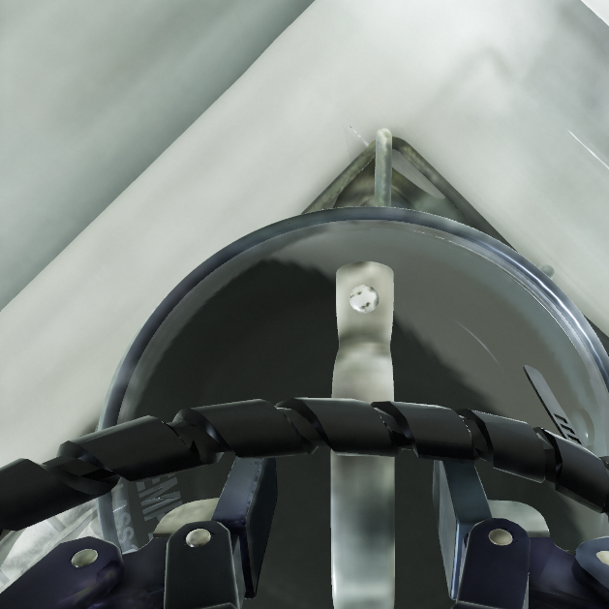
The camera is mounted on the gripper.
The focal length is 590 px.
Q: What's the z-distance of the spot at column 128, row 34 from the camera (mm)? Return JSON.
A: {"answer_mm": 274}
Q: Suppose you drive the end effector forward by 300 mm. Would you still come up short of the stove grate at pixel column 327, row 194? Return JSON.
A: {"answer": false}
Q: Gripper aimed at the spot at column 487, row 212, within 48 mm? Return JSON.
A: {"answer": false}
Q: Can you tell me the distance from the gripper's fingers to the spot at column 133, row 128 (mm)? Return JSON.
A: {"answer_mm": 262}
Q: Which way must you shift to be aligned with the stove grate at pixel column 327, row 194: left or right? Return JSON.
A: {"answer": "left"}
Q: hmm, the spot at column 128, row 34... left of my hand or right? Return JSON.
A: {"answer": "left"}
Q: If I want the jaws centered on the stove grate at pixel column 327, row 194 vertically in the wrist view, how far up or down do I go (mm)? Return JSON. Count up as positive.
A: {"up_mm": 41}
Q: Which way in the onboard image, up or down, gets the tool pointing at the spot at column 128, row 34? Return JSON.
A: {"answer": "up"}
